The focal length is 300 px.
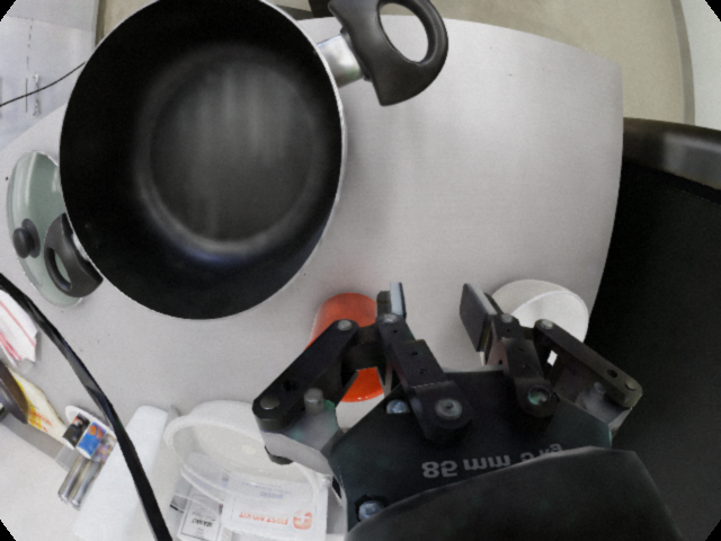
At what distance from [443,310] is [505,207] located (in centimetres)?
13.3

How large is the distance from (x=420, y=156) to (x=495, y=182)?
3.22 inches

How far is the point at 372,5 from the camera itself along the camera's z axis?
123mm

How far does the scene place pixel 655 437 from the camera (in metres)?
0.23

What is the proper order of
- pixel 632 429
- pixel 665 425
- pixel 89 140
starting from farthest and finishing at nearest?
1. pixel 632 429
2. pixel 665 425
3. pixel 89 140

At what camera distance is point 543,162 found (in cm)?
26.5

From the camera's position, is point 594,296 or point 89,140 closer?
point 89,140

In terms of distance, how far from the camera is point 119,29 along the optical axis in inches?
4.60

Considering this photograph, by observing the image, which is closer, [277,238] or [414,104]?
[414,104]

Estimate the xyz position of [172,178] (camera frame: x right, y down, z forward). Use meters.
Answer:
(-0.193, -0.095, 0.260)

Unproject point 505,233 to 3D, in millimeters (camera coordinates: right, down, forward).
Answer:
(155, -39, 297)

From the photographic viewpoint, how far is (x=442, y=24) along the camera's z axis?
0.409 feet

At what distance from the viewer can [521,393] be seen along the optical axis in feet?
0.23

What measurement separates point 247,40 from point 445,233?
0.27 m

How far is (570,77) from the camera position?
22.3 cm

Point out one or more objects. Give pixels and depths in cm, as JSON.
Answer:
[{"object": "black pot", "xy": [194, 187], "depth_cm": 26.5}]

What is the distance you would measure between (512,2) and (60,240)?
1.59 meters

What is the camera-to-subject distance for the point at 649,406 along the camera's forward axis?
0.26m
